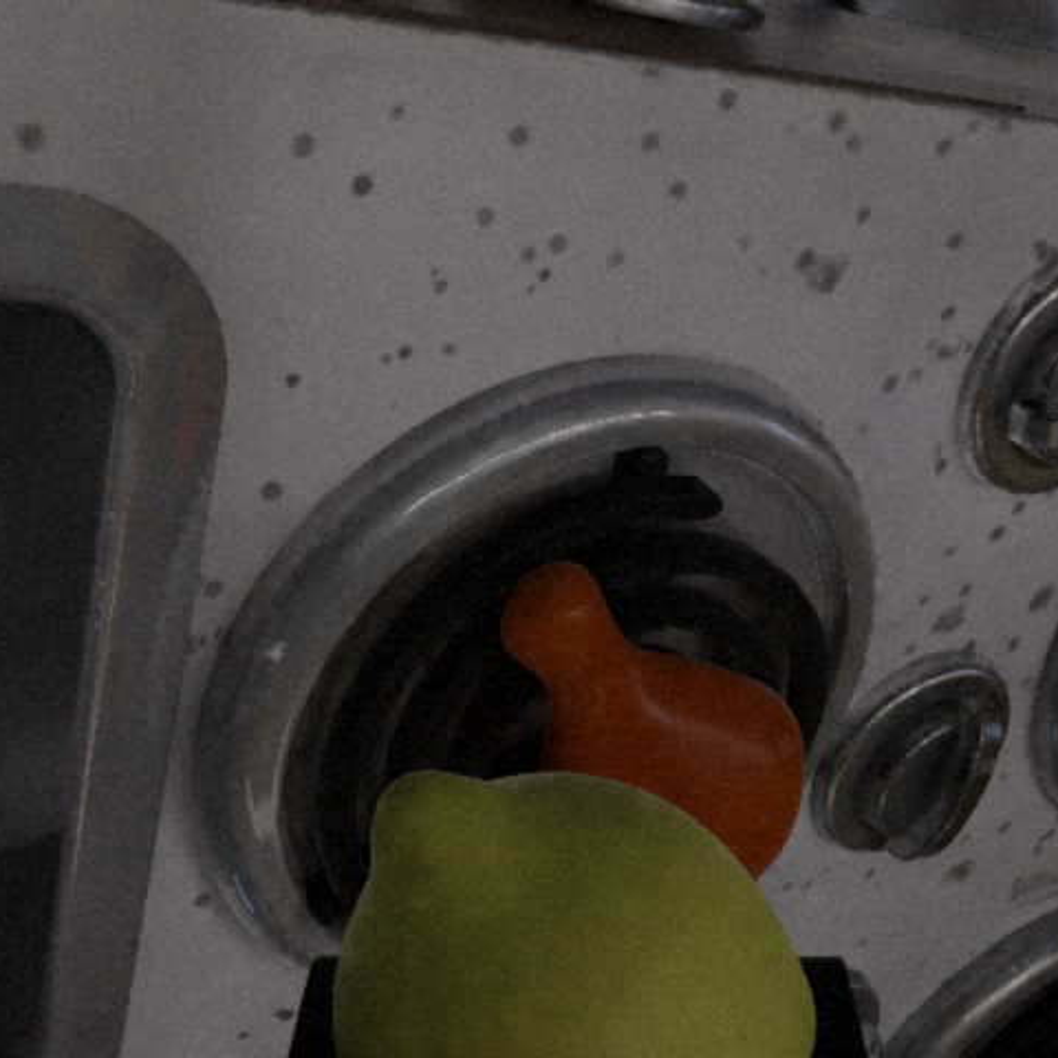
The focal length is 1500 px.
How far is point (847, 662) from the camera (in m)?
0.294
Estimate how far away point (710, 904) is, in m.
0.119
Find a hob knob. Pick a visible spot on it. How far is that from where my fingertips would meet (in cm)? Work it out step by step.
Where the fingertips would meet: at (583, 1003), depth: about 14.4 cm
Hob knob: at (902, 803), depth: about 33.1 cm
Forward = object depth - fingertip depth = 33.1 - 14.4 = 18.7 cm
Right of the fingertips: about 7.0 cm
Down from the fingertips: about 1.5 cm
Total distance = sqrt(forward^2 + right^2 + down^2) = sqrt(18.7^2 + 7.0^2 + 1.5^2) = 20.0 cm
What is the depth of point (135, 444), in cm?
20.6
